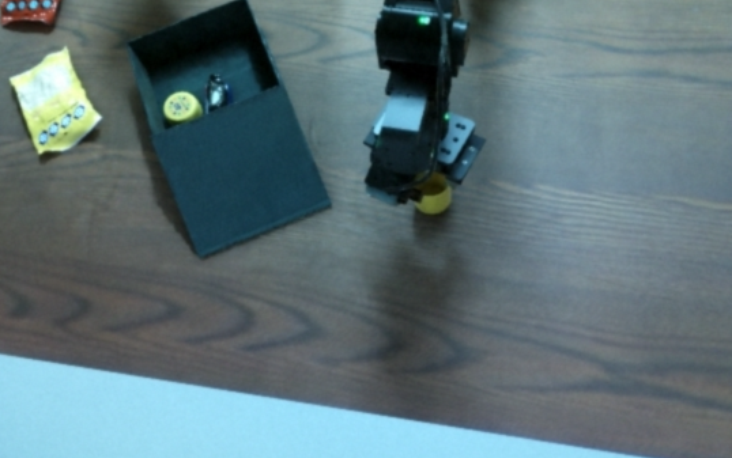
**Depth estimate for the spot at pixel (713, 53), please.**
Depth: 103.5 centimetres.

**Using depth, how far is the dark green container at (249, 182) from the spot at pixel (525, 124)?**
The distance is about 40.3 centimetres.

**Estimate the camera's range to the dark green container at (249, 182).**
Maybe 101.3 centimetres.

**the depth at the yellow candy bag at (49, 118)?**
Maybe 112.1 centimetres.

**What's the camera's distance to the spot at pixel (693, 431)?**
84.1 centimetres from the camera.

**Estimate the distance that separates the spot at pixel (538, 42) and the spot at pixel (206, 150).**
51.8 centimetres or so.

**What's the distance from my viewpoint to the spot at pixel (525, 124)?**
It's roughly 103.0 centimetres from the lens.

